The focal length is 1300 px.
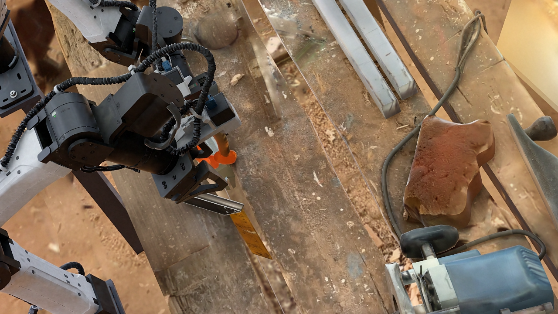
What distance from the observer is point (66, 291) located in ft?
5.980

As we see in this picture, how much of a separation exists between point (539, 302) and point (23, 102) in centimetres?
99.8

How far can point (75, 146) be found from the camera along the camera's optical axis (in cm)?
155.0

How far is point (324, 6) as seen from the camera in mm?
2207

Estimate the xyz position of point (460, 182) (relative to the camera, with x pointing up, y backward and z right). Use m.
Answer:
(-0.038, -1.959, 0.274)

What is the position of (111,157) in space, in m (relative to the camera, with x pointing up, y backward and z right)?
(0.000, -1.613, -0.208)

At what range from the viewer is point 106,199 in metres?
2.771

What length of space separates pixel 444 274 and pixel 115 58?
665mm

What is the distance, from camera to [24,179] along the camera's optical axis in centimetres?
158.2

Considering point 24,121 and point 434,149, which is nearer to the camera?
point 24,121

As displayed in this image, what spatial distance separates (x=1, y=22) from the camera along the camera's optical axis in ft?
7.261

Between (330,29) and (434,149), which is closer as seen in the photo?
(434,149)

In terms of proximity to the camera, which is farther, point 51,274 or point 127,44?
point 127,44

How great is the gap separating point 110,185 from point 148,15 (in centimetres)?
80.7

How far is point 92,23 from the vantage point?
206.5 centimetres

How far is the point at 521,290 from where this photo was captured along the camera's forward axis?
180.8cm

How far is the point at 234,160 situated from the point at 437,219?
370 millimetres
